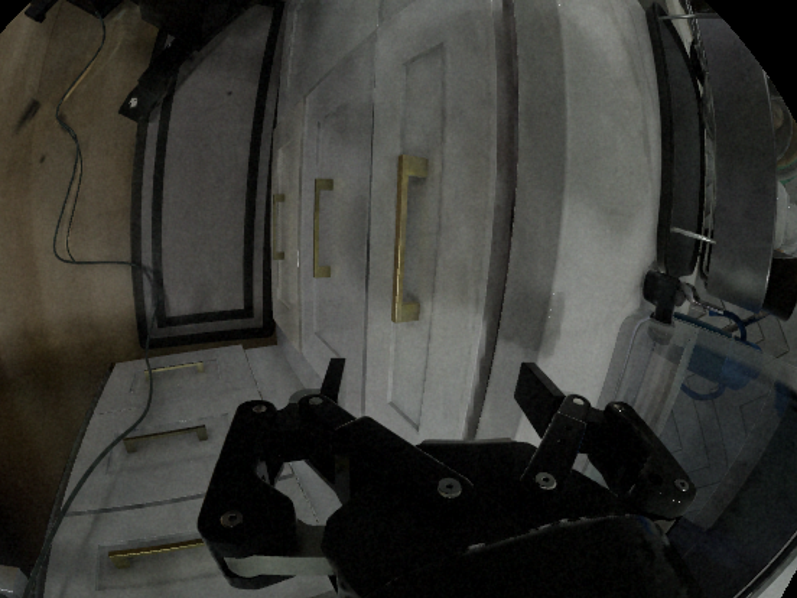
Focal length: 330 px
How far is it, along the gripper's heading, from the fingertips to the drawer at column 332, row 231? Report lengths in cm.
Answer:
34.2 centimetres
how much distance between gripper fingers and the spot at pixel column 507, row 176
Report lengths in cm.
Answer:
14.6 centimetres
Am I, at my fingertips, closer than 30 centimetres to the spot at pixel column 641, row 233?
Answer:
Yep
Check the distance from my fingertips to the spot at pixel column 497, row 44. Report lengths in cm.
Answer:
23.1 centimetres
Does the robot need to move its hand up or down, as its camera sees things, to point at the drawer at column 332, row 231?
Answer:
Up
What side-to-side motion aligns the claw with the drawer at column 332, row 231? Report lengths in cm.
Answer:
Left by 9.0 centimetres
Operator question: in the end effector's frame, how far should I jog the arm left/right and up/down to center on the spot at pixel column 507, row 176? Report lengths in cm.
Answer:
Right by 6.3 centimetres / up by 10.8 centimetres
